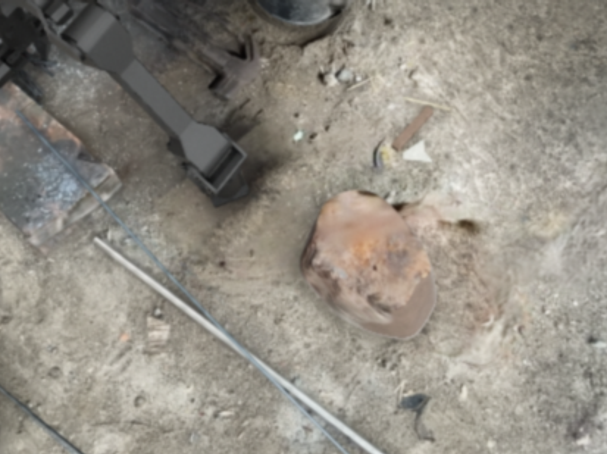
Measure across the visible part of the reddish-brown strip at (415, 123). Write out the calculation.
Actual size ≈ 10.2 cm
Edge pixels: (393, 149), (430, 108)
Apparent size = √((430 − 393)² + (149 − 108)²) = 55 px
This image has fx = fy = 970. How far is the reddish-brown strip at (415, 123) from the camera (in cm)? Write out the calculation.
Depth = focal length × actual size / apparent size = 970 × 10.2 / 55 = 179.9 cm
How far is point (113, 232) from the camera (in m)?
1.618
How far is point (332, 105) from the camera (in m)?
1.734
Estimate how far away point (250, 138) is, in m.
1.705
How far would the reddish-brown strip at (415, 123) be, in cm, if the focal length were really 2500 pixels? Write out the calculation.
Depth = focal length × actual size / apparent size = 2500 × 10.2 / 55 = 463.6 cm
